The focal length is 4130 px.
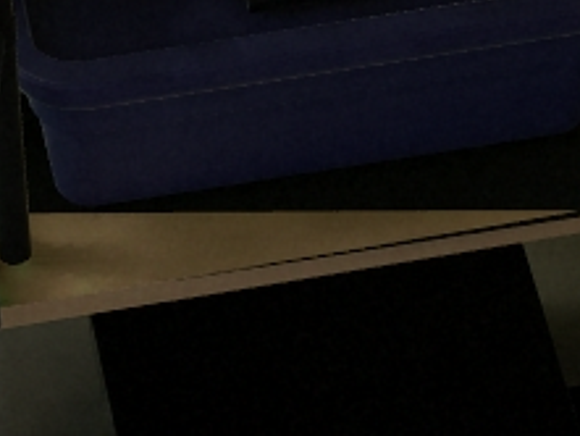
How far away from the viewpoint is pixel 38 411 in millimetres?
4760

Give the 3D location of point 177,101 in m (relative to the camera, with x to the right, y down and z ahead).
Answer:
(-0.105, -0.109, 3.864)

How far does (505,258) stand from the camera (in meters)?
4.71

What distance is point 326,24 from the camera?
3832 millimetres

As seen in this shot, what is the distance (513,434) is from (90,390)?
1.748 ft

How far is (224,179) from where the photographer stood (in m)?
3.99

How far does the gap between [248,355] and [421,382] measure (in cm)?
19.7

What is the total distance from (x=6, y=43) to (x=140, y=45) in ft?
0.57

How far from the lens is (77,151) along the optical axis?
12.831 ft

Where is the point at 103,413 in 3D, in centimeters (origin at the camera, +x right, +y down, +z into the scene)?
(-21.4, 22.5, 475.8)

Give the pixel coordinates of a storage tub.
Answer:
(213, 135)

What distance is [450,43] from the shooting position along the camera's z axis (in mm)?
3839

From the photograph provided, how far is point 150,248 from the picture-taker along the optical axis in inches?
155.50

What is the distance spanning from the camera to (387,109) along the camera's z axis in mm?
3944

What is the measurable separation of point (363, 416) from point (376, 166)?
2.016ft
